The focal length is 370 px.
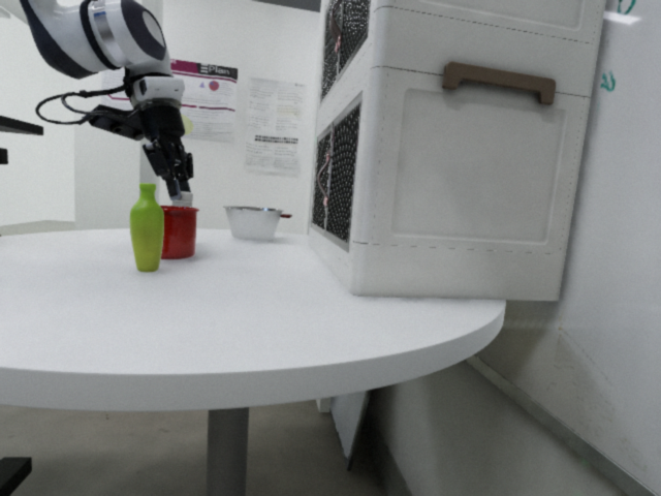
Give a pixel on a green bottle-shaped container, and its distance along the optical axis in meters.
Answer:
(142,228), 0.487 meters

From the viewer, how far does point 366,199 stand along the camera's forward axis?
1.449ft

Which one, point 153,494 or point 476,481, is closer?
point 476,481

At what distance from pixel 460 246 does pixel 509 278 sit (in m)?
0.086

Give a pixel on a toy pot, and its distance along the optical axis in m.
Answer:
(241,219), 0.881 m

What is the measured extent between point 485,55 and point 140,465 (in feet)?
4.477

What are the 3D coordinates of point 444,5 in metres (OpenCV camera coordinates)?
(0.131, -0.278, 0.424)

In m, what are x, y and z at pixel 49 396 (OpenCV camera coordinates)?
(-0.178, 0.094, 0.233)

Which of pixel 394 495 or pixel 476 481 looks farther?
pixel 394 495

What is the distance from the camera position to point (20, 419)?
4.246 feet

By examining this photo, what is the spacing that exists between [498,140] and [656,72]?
169 millimetres

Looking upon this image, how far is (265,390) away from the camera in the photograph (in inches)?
9.99

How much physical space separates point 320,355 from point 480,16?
42.7 cm

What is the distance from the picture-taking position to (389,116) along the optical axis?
1.411 ft

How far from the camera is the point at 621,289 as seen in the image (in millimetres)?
431

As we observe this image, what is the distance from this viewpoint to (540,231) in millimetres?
490

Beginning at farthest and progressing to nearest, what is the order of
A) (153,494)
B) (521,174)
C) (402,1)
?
1. (153,494)
2. (521,174)
3. (402,1)

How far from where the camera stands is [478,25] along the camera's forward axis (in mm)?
433

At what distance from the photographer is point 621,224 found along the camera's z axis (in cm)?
43.5
